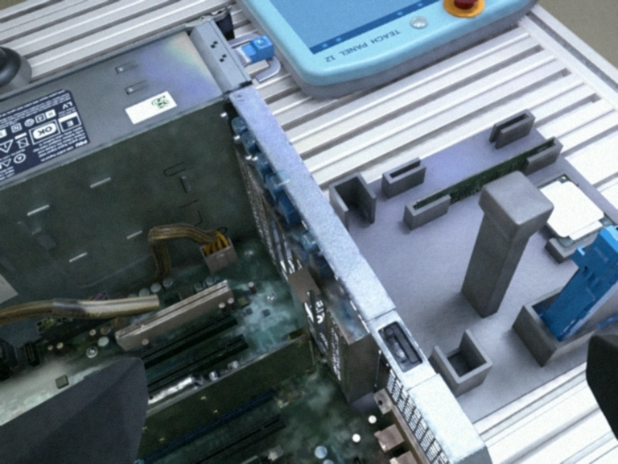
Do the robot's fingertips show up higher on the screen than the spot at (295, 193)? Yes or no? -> no
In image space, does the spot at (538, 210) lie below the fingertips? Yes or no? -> no
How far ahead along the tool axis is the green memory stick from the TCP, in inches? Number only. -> 14
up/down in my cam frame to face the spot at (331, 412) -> down
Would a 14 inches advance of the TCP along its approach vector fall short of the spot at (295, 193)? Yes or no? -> no
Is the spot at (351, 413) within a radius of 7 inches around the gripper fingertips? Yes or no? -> no
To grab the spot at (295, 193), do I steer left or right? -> left
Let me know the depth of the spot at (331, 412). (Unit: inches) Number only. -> 15
